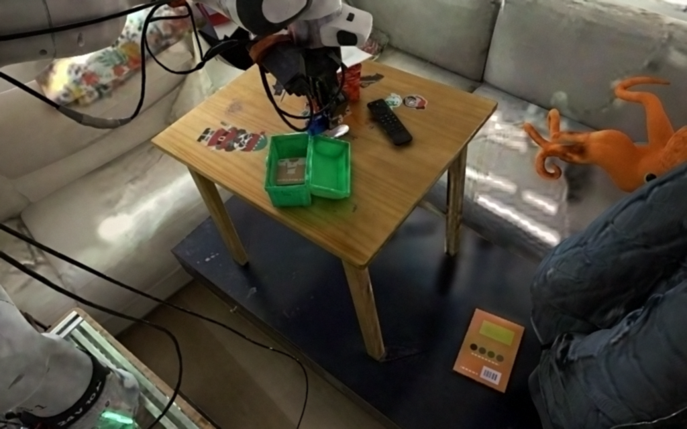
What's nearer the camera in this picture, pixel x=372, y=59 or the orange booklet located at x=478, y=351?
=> orange booklet located at x=478, y=351
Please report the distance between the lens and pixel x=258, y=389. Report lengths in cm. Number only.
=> 156.8
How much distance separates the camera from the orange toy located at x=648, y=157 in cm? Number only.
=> 126.0
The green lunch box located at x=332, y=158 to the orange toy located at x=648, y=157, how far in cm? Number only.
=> 95.8
